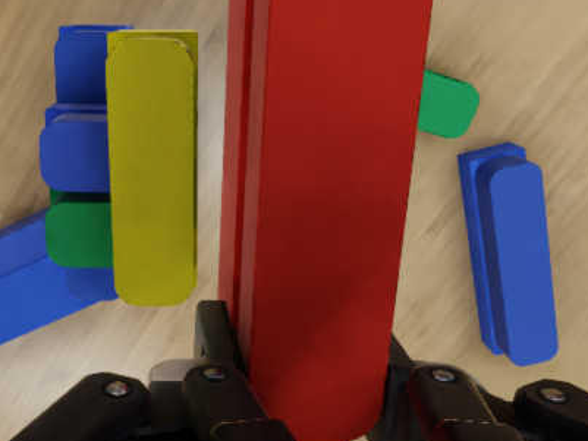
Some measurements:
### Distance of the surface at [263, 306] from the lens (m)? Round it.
0.13 m.

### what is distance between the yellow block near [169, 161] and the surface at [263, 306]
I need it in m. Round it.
0.10 m.

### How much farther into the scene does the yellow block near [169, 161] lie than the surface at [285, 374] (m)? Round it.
0.08 m.

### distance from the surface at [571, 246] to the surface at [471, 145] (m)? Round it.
0.09 m.

